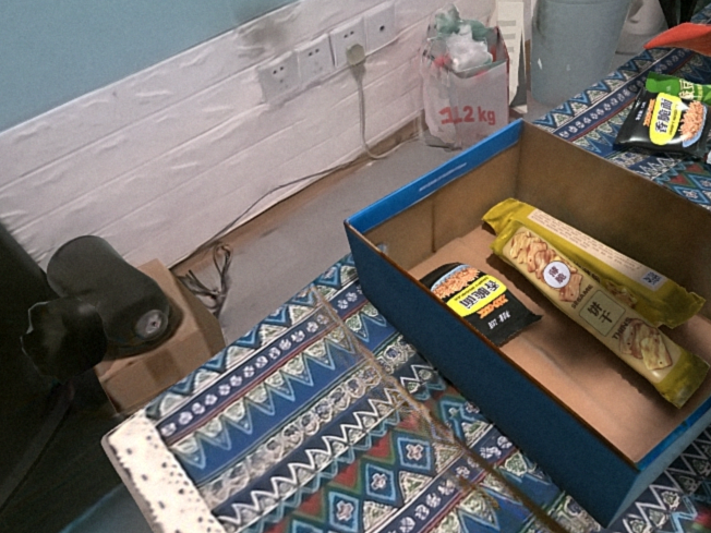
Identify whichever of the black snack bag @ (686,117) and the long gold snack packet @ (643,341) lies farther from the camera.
black snack bag
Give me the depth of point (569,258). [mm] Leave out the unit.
544
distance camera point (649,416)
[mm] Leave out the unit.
464
